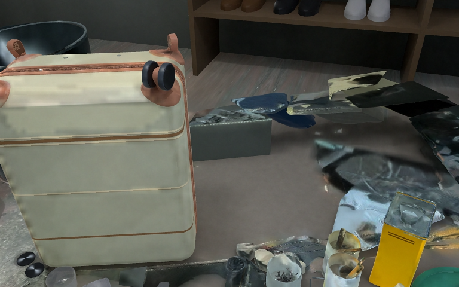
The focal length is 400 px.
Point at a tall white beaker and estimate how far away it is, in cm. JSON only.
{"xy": [341, 270], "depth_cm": 88.9}
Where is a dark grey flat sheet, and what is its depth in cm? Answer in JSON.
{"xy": [134, 281], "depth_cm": 98.3}
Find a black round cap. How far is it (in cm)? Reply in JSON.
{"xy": [39, 268], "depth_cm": 101.8}
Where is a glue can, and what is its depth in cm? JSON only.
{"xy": [399, 231], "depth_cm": 84.8}
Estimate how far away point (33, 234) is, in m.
0.94
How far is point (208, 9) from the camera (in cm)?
186.6
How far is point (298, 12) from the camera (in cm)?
176.4
